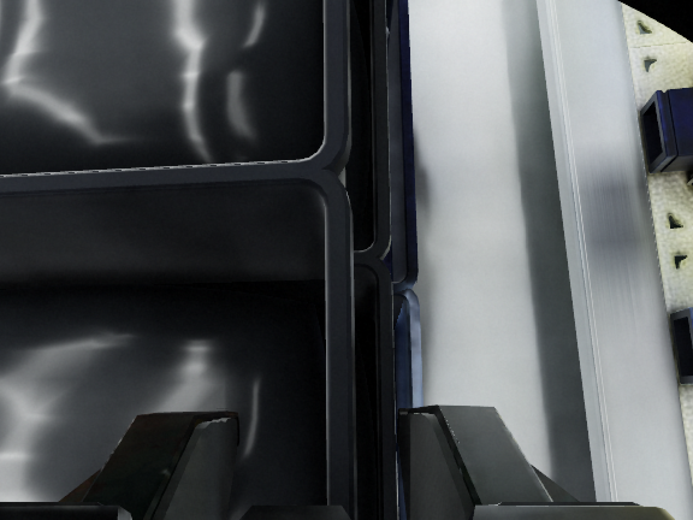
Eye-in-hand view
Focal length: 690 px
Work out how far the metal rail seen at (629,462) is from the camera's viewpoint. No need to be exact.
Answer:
about 20cm
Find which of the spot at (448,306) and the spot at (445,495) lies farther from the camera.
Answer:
the spot at (448,306)
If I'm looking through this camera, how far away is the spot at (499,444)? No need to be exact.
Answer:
about 7cm
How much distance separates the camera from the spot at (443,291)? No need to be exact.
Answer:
about 28cm
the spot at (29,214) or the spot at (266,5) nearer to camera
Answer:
the spot at (29,214)
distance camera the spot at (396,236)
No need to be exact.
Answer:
about 25cm
